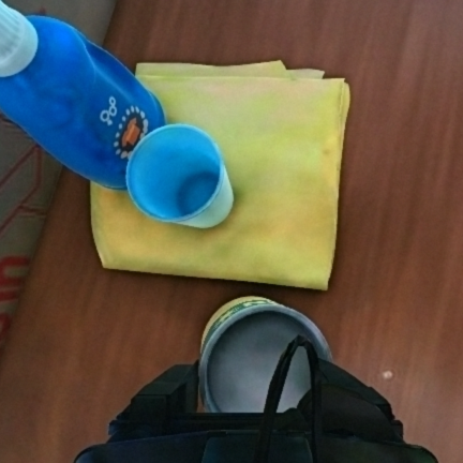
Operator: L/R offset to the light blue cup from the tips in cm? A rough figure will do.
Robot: Just about 4 centimeters to the left.
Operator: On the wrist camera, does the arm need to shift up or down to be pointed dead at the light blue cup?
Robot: It has to go up to point at the light blue cup.
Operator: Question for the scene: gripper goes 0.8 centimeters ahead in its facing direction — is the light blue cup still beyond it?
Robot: Yep
